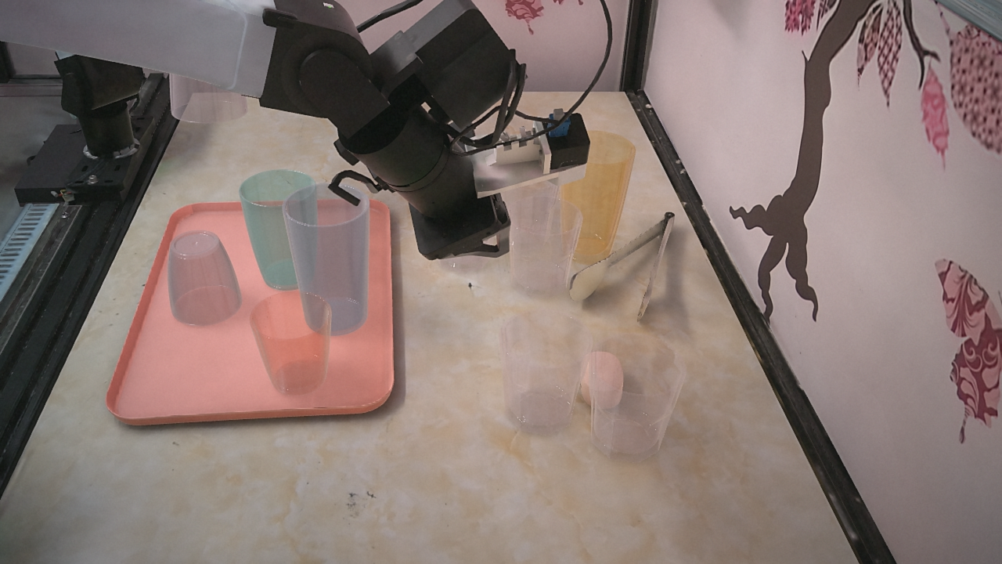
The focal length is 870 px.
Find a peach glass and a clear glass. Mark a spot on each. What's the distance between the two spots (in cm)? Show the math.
Peach glass: at (300, 356), depth ~ 78.9 cm
Clear glass: at (554, 367), depth ~ 74.3 cm
Difference across the image ~ 22.8 cm
Depth difference = 78.9 - 74.3 = 4.6 cm
Straight-line distance = sqrt(difference across the image**2 + depth difference**2) = sqrt(22.8**2 + 4.6**2) = 23.3 cm
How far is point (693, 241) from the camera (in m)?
1.08
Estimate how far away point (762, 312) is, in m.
0.99
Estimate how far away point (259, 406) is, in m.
0.82
